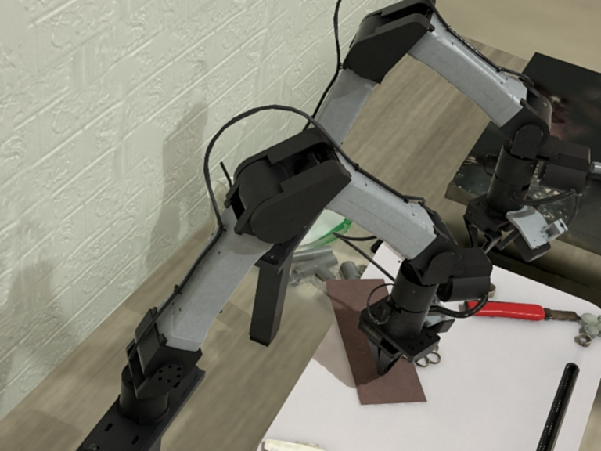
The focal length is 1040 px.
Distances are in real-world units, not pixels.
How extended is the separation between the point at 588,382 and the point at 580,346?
0.247 ft

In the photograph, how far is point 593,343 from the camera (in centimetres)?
164.6

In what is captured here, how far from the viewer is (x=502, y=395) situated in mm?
1531

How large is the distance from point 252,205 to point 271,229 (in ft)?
0.115

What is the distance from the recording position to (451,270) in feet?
4.474

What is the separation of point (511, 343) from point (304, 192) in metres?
0.600

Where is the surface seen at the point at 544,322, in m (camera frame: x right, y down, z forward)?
(0.391, 0.155, 1.667)

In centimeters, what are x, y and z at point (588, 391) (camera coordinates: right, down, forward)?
(43.2, 25.0, 156.2)

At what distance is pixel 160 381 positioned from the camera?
1.307 metres

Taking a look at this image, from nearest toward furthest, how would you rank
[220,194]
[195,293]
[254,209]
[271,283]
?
[254,209] → [195,293] → [271,283] → [220,194]

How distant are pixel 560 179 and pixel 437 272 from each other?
0.313 m

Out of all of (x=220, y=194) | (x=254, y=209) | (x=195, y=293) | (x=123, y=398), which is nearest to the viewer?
(x=254, y=209)

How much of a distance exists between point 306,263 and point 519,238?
0.571 m

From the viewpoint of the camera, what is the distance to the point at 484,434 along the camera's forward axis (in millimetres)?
1469

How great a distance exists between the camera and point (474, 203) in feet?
5.254

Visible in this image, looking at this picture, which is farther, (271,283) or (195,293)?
(271,283)

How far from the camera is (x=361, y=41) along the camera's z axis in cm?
144.6

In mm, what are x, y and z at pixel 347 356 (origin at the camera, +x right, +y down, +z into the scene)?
(69, 195, 1545)

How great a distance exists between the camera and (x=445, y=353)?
1.580 m

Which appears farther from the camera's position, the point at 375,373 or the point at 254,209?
the point at 375,373

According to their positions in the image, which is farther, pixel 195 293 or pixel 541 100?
pixel 541 100

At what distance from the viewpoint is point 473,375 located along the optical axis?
155.4 cm

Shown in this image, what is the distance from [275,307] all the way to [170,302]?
1.832 feet
